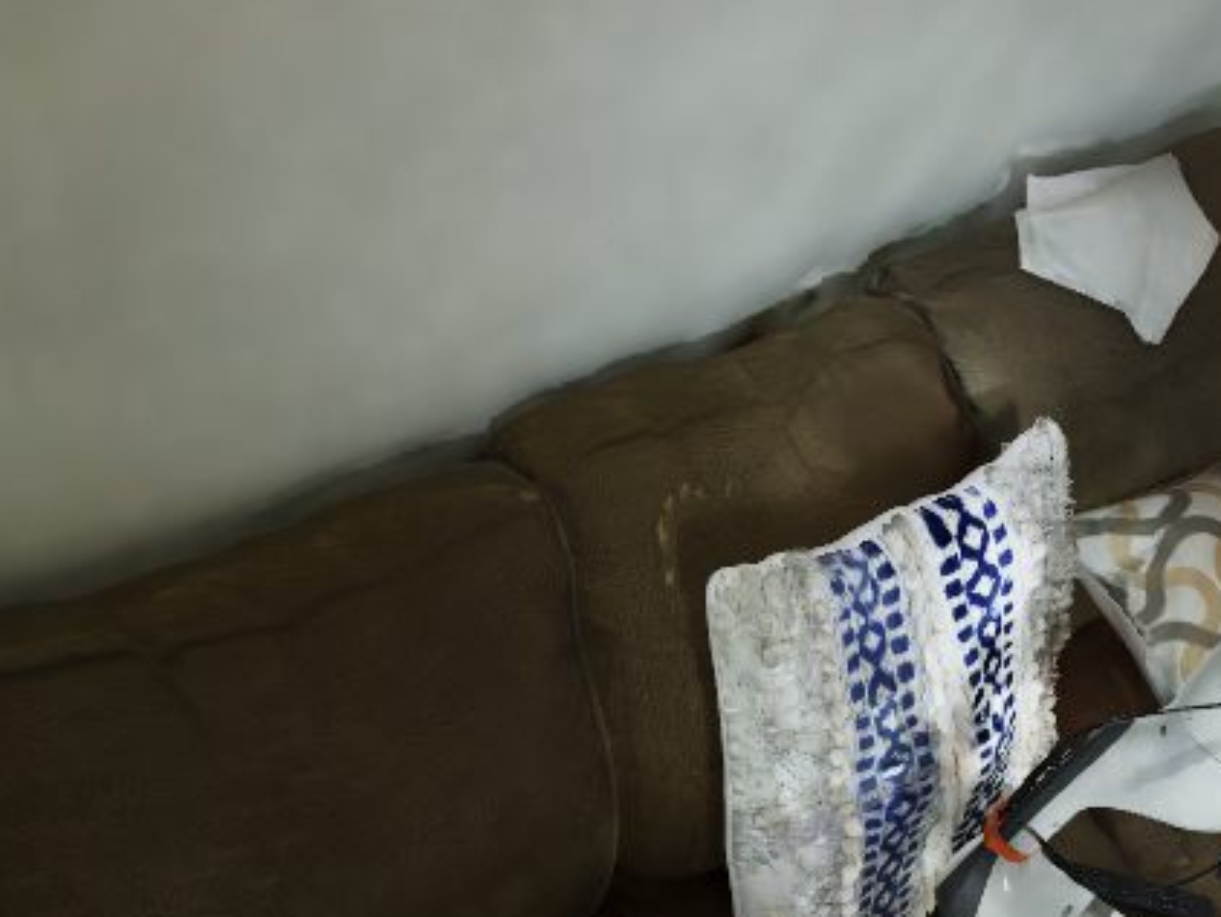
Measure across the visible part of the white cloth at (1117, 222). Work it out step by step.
True span ≈ 22.7 cm
Edge pixels: (1038, 176), (1203, 274)
Apparent span = √((1203 - 1038)² + (274 - 176)²) = 192 px
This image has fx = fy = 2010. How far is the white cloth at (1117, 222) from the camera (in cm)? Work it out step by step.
Depth = focal length × true span / apparent span = 2010 × 22.7 / 192 = 237.6 cm
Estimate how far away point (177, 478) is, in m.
1.710
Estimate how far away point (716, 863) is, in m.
2.063
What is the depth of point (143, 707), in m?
1.594
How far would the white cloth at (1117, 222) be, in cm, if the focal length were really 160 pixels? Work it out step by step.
Depth = focal length × true span / apparent span = 160 × 22.7 / 192 = 18.9 cm
